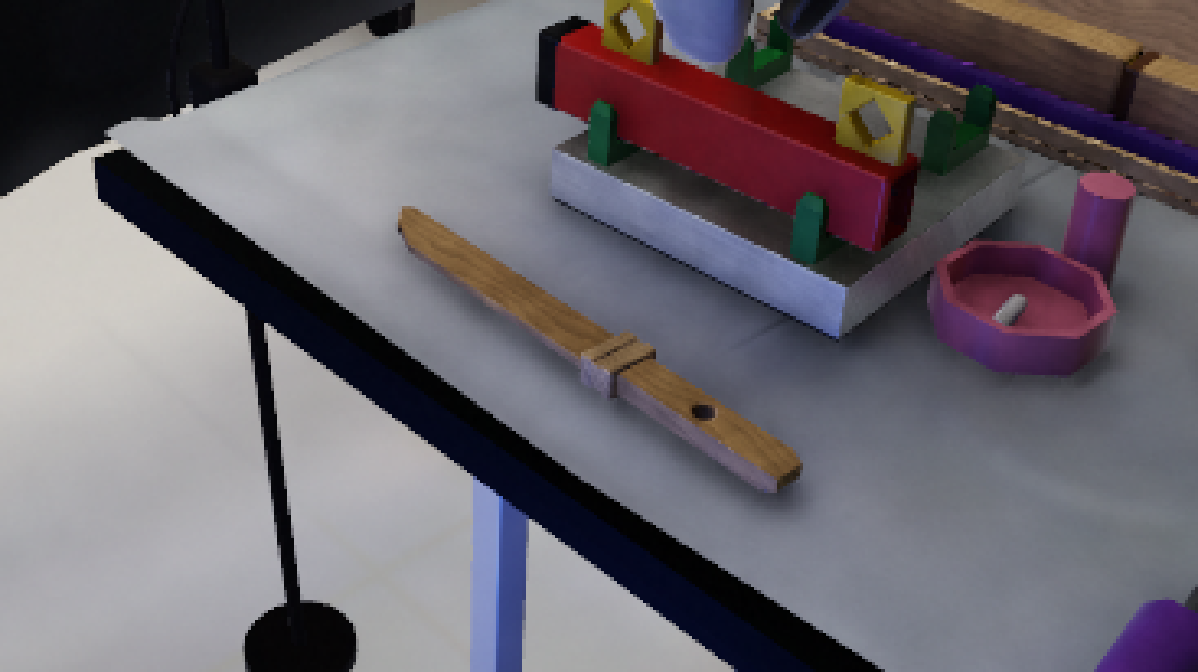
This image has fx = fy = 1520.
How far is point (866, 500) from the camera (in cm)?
44.0
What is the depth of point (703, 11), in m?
0.461
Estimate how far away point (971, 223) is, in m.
0.553
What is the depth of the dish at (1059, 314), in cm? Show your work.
Actual span ≈ 6.1 cm
Edges: (947, 254), (1112, 282)
Span in the image = √((1112 - 947)² + (282 - 254)²) = 167 px
Depth = focal length · actual span / span in the image = 1520 · 6.1 / 167 = 55.5 cm
